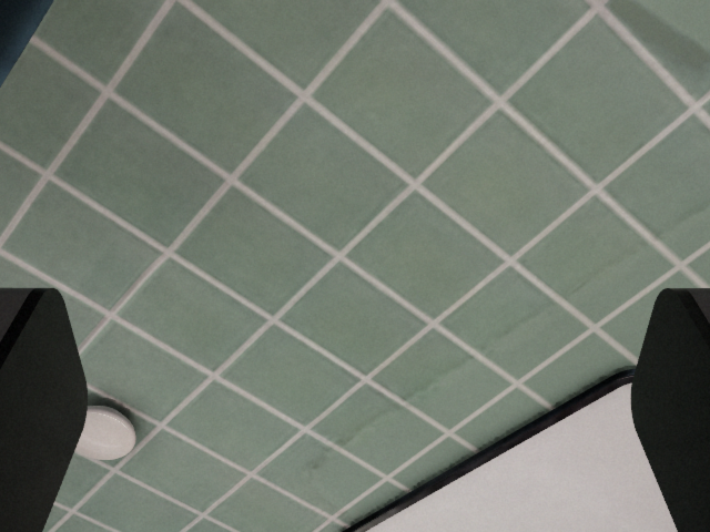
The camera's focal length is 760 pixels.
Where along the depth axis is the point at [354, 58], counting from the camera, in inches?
9.0
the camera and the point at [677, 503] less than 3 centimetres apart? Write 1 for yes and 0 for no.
0
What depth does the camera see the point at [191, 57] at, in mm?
228
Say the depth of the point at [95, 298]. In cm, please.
28.2
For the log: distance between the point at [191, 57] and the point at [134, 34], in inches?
0.7
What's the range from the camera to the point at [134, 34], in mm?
225
